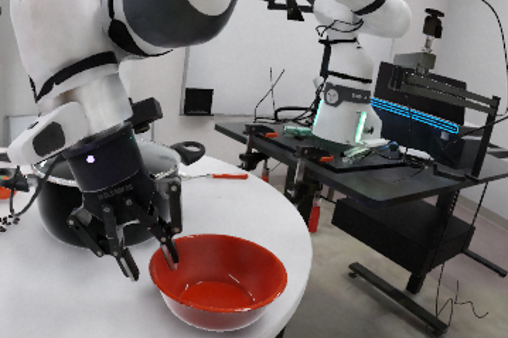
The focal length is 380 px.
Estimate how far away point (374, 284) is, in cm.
185.2
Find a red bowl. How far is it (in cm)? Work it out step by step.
Location: (234, 299)
Endpoints: (153, 282), (286, 282)
Size in the image = 286 - 153 = 133 px
Physical size ≈ 15.1 cm
Depth = focal length · physical size / size in the image = 380 · 15.1 / 133 = 43.1 cm
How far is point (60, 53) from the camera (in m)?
0.278
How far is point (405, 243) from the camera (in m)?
1.275
